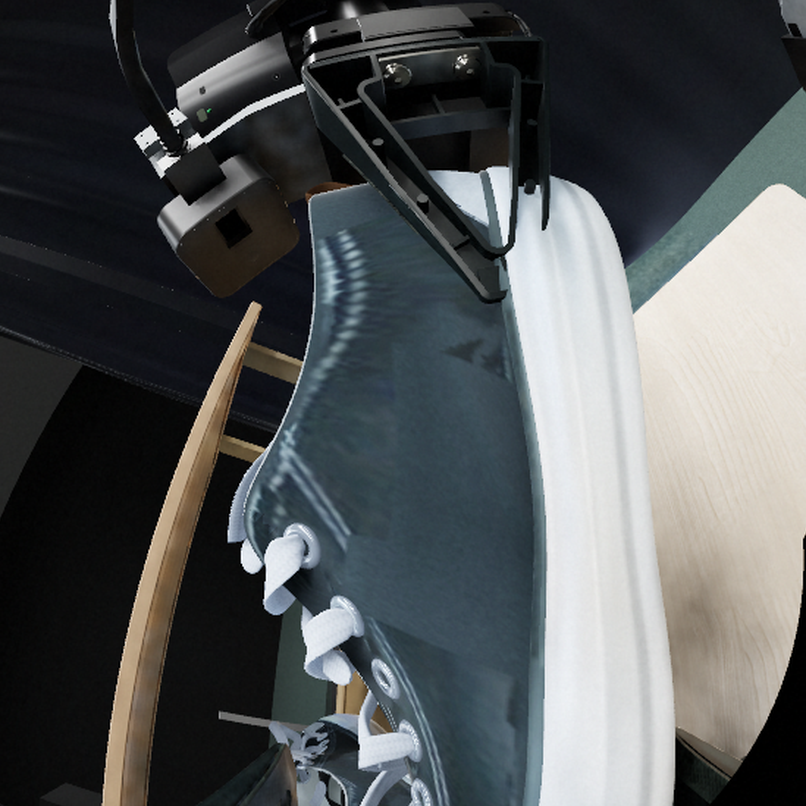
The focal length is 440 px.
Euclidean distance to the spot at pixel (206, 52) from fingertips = 29.6 cm
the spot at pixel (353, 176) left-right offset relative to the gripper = Left: 3.9 cm
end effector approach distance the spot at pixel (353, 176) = 7.5 cm
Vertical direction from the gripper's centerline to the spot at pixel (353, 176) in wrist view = Up
